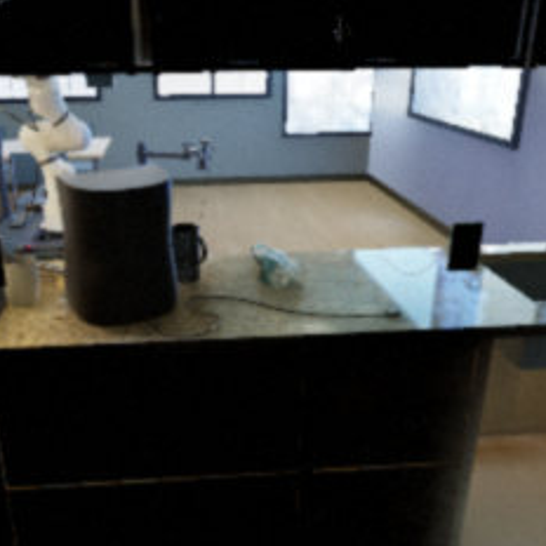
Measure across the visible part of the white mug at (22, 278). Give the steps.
Real span ~ 15.1 cm
Endpoints: (22, 254), (22, 308)
Span in the image = 308 - 254 = 54 px
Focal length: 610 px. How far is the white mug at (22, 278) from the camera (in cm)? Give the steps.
Depth = focal length * real span / span in the image = 610 * 15.1 / 54 = 170.6 cm
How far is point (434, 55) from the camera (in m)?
1.25
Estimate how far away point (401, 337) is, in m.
1.48
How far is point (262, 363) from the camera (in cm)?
148.5
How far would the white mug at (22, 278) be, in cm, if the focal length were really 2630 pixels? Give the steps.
Depth = focal length * real span / span in the image = 2630 * 15.1 / 54 = 735.4 cm
